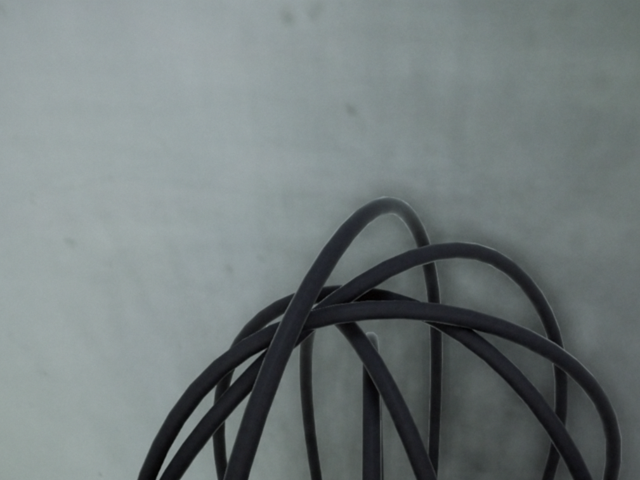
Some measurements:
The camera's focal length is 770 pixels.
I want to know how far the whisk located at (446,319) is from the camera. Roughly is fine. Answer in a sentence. The camera is 3in from the whisk located at (446,319).
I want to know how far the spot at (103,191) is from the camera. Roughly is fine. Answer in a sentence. The camera is 6in from the spot at (103,191).
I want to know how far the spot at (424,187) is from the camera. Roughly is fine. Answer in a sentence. The camera is 4in from the spot at (424,187).
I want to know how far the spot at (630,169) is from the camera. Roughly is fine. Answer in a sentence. The camera is 4in from the spot at (630,169).
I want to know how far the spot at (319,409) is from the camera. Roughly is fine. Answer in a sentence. The camera is 6in from the spot at (319,409).
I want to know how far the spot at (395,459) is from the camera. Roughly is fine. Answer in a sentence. The camera is 5in from the spot at (395,459).
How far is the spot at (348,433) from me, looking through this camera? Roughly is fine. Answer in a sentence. Its depth is about 6in.
